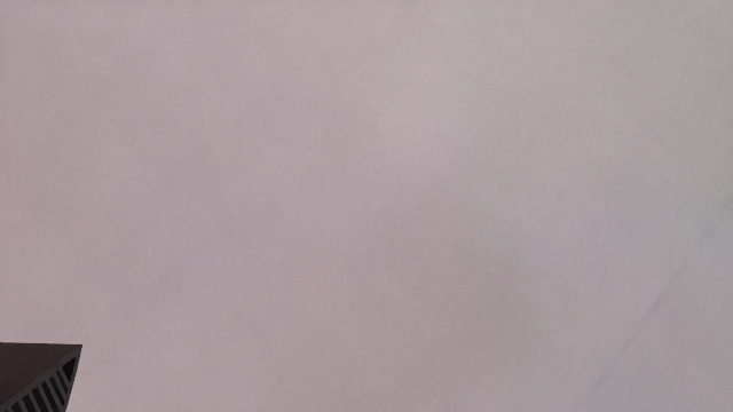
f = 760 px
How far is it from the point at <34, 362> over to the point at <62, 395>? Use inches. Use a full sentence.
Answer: The point at <62, 395> lies at a distance from the point at <34, 362> of about 0.3 inches.
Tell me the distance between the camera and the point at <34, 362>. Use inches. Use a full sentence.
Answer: The camera is separated from the point at <34, 362> by 5.9 inches.
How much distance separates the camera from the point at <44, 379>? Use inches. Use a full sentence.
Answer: The distance from the camera to the point at <44, 379> is 5.7 inches.
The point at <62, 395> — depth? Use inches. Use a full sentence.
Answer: The z-distance from the camera to the point at <62, 395> is 5.9 inches.
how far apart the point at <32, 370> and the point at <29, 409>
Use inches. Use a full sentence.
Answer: The point at <32, 370> and the point at <29, 409> are 0.3 inches apart.
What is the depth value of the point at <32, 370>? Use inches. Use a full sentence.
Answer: Relative to the camera, the point at <32, 370> sits at a depth of 5.7 inches.
